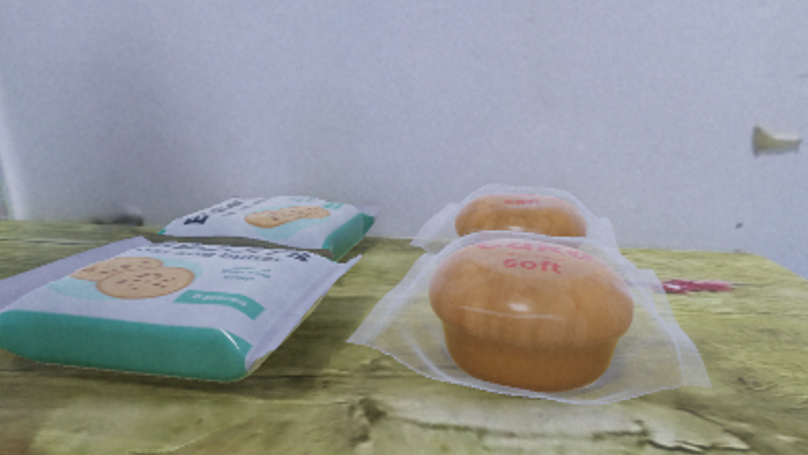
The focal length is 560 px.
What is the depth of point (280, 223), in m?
0.26
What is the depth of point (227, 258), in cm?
20.2
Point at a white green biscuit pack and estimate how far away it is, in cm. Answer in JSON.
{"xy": [103, 325], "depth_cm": 15.8}
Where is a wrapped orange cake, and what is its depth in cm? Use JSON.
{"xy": [631, 345], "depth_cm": 14.0}
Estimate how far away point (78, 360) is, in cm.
16.3
